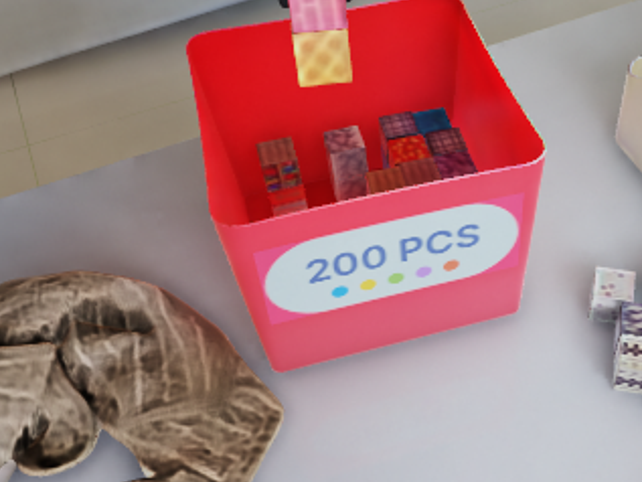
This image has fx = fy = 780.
Prompt: is the camera less than 200 mm away from the surface at (x=509, y=158)
Response: No.

Prompt: I need to know which is nearer the camera, the surface at (x=197, y=320) or the surface at (x=367, y=250).
Response: The surface at (x=367, y=250).

Prompt: What's the camera's distance to the surface at (x=69, y=418)?
Response: Around 379 mm.

Prompt: How far off is the surface at (x=262, y=108) from whoever took this picture?
Response: Around 438 mm.

